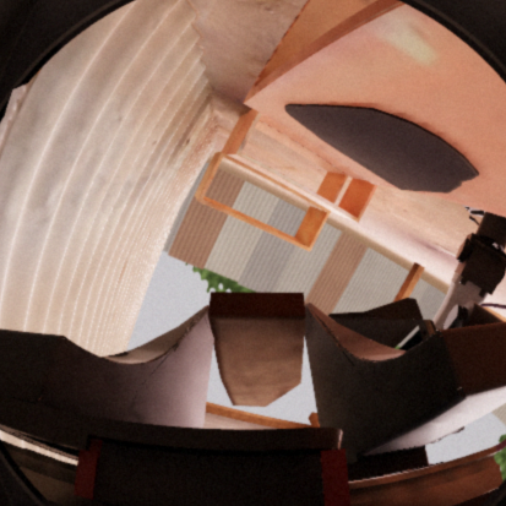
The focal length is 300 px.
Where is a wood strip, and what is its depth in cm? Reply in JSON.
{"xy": [254, 369], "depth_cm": 18.0}
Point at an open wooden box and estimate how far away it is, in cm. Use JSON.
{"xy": [302, 237], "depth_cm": 103.8}
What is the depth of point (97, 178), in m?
0.402
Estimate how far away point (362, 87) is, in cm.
9.8
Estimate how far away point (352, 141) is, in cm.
16.0
